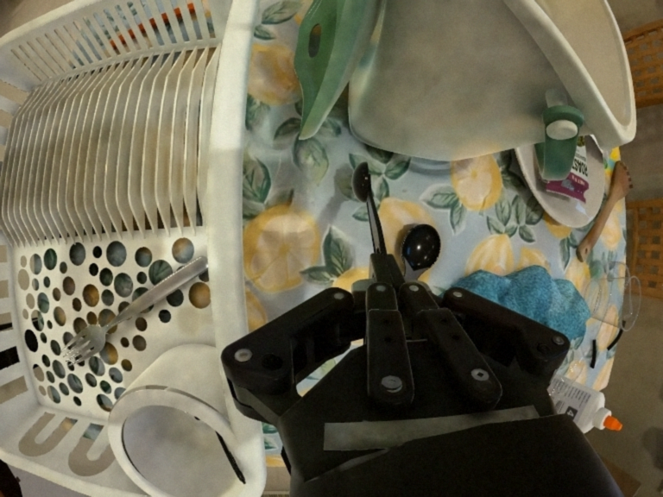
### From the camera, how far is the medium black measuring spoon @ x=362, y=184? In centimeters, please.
23.1 centimeters

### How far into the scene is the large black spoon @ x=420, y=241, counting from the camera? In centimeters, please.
29.4 centimeters

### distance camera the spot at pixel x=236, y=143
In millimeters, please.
168 millimeters

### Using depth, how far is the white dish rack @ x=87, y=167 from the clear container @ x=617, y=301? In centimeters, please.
64.1 centimeters

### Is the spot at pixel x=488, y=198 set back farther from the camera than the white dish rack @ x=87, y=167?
yes

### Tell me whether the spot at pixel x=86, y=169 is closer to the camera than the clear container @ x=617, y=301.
yes

